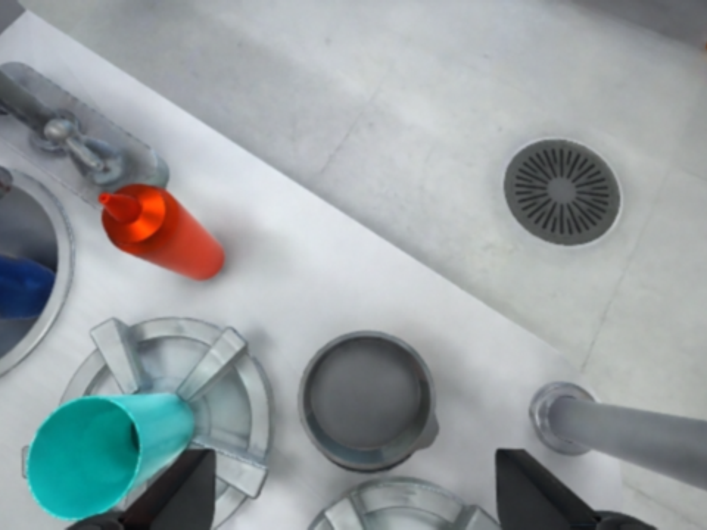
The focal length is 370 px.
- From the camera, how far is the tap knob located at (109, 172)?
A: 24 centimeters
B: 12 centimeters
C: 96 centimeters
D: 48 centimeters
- A
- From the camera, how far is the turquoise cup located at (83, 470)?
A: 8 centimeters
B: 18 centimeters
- B
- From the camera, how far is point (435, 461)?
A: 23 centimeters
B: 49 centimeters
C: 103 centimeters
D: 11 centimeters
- A
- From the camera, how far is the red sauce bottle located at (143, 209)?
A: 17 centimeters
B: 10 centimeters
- A
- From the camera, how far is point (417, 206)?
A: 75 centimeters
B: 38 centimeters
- A
